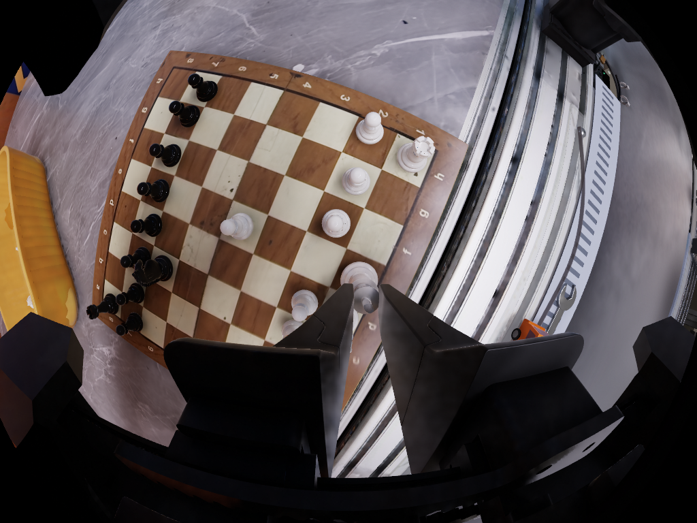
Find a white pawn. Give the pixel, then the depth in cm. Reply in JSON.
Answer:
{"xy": [330, 225], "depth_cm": 12.8}

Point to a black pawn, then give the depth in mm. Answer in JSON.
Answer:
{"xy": [167, 156], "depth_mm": 133}

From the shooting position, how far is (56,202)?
0.506 feet

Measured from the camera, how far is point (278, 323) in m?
0.160

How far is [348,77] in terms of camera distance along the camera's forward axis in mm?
150

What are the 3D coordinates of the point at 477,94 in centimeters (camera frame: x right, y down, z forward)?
(10.6, -13.7, 16.8)

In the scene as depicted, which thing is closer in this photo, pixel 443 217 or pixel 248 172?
pixel 248 172

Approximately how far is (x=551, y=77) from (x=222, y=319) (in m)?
0.344

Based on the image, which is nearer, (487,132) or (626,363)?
(487,132)

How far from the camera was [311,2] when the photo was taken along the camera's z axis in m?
0.137

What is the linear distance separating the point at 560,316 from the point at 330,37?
291 mm

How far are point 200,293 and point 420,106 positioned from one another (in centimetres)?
19.6

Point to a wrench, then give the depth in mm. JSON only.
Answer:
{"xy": [555, 321], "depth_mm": 174}

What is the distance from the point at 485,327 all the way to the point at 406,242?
0.100m

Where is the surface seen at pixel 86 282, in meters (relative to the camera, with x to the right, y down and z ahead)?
(-0.261, 0.021, 0.168)

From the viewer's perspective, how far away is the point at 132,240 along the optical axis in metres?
0.150

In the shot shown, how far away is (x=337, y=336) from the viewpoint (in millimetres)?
64

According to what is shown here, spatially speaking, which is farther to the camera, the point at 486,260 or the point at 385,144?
the point at 486,260

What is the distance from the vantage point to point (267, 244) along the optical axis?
0.501 ft

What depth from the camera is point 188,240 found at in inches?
5.96
